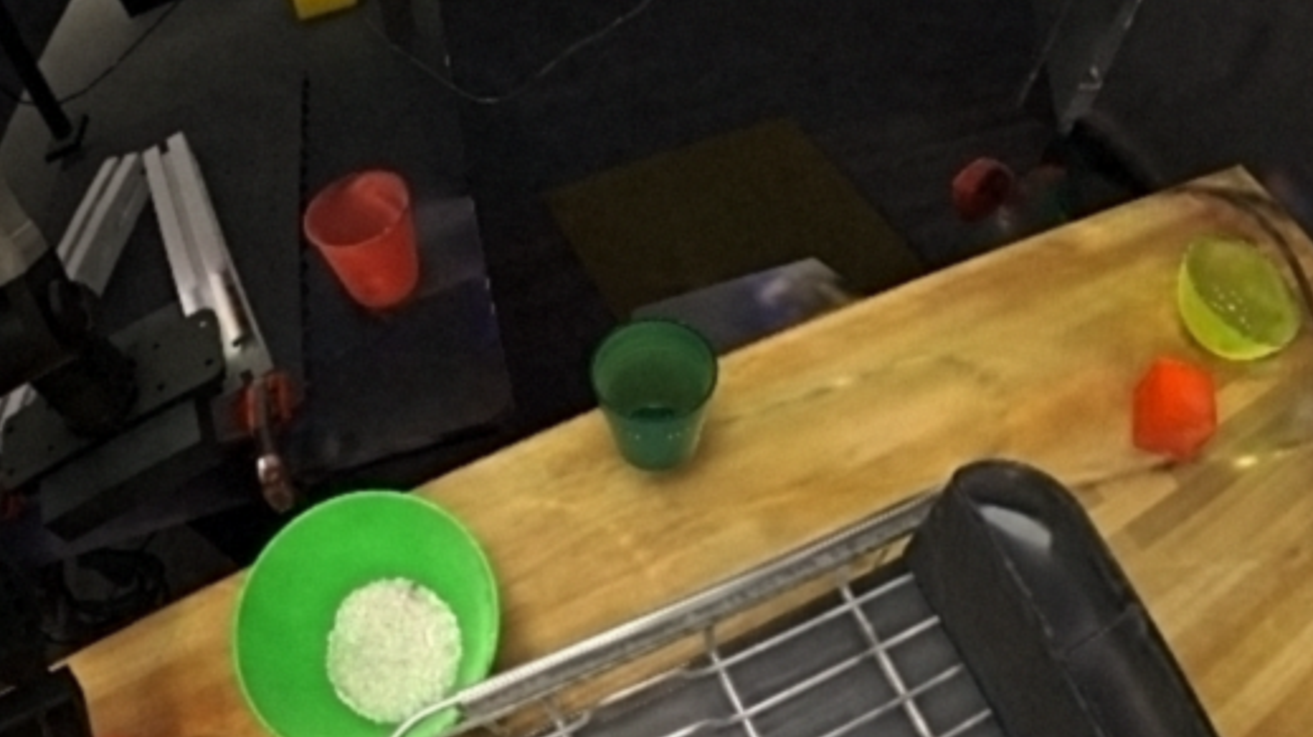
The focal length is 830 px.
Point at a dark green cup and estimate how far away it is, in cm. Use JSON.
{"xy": [650, 381], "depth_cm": 54.1}
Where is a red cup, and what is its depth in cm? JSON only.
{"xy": [340, 229], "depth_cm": 55.7}
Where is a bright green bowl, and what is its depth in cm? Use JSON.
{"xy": [328, 543], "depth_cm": 46.0}
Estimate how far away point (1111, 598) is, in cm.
36.6
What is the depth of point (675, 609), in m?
0.375
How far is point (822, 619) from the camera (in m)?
0.446
